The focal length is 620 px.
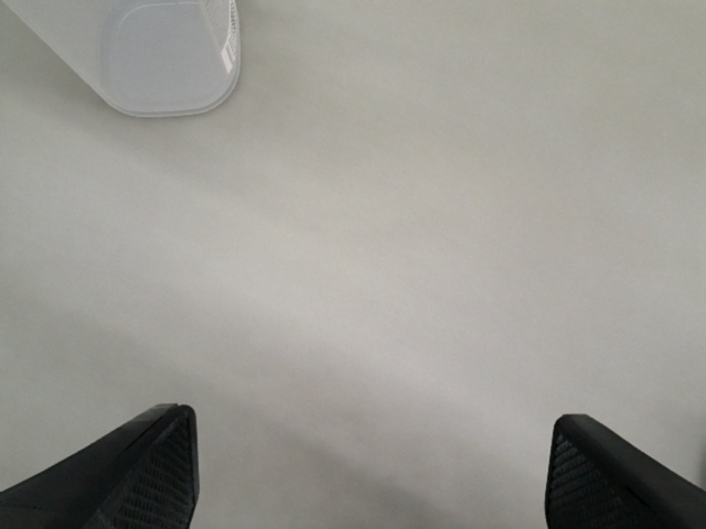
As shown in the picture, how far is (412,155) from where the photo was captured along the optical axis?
0.827 feet

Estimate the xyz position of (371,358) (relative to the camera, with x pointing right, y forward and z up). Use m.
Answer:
(0.007, 0.237, -0.036)

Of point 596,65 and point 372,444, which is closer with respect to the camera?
point 372,444

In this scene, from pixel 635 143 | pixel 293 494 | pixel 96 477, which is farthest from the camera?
pixel 635 143

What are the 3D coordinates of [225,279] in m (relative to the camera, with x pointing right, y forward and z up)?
(-0.050, 0.244, -0.006)

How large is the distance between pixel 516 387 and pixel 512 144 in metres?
0.098

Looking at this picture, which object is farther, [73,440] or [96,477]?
[73,440]

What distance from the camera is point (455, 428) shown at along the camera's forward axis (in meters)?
0.231

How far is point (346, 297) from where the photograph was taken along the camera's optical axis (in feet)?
0.792

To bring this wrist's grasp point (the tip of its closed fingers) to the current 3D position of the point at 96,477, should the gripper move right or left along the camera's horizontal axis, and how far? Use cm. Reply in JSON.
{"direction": "left", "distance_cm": 3.9}

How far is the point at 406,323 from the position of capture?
23.9 centimetres

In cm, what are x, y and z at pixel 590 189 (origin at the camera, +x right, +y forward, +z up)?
(9.6, 24.8, 3.0)

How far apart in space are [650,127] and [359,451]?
0.176 m

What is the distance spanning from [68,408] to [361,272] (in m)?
0.124

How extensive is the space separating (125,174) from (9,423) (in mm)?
106

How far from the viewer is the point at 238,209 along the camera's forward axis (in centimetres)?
24.9

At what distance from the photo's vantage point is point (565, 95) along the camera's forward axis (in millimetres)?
256

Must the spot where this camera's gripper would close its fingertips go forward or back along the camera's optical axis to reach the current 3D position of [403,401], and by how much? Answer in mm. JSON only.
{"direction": "forward", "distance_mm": 114}

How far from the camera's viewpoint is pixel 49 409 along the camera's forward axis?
9.27 inches

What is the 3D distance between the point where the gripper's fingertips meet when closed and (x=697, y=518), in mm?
58

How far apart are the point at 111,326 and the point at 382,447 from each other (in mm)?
115

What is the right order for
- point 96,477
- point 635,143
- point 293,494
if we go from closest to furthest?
point 96,477
point 293,494
point 635,143

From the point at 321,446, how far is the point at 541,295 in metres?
0.102

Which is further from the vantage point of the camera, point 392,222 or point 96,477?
point 392,222

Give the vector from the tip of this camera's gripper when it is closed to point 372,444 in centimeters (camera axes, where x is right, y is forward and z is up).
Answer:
(0.4, 11.1, -3.0)

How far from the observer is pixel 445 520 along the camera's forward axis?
225 millimetres

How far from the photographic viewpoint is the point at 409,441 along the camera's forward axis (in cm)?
23.1
